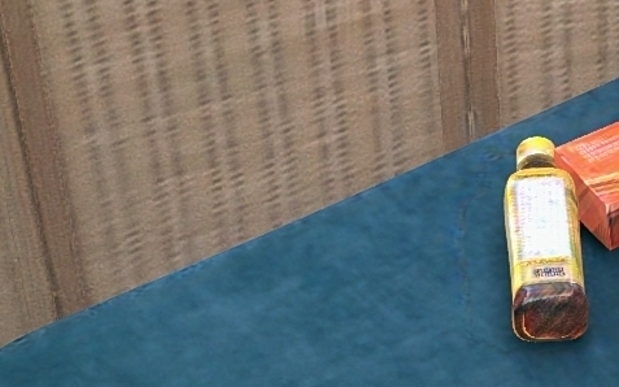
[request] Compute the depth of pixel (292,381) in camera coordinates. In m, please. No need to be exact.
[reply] 2.2 m
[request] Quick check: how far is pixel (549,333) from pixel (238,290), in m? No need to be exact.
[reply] 0.3 m
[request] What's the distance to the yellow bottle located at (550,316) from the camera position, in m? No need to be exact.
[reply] 2.1 m
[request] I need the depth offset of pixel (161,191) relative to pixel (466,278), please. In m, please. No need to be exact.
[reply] 0.8 m
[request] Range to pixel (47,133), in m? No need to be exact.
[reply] 2.9 m
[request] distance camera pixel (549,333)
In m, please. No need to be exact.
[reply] 2.2 m
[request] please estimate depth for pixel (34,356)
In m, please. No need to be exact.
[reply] 2.2 m
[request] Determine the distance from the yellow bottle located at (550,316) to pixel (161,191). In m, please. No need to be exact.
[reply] 1.0 m
